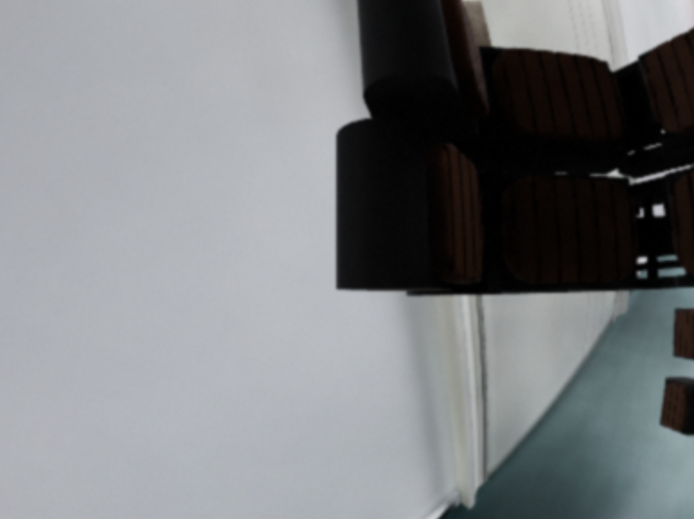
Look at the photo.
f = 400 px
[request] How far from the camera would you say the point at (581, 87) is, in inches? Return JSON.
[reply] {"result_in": 2.4}
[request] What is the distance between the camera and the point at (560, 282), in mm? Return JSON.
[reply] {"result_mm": 60}
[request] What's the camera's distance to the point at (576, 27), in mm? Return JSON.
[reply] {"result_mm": 803}
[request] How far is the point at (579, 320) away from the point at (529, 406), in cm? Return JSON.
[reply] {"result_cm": 32.7}
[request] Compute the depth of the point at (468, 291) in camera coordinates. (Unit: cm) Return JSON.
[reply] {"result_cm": 6.5}
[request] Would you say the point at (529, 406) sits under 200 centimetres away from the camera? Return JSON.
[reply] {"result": true}
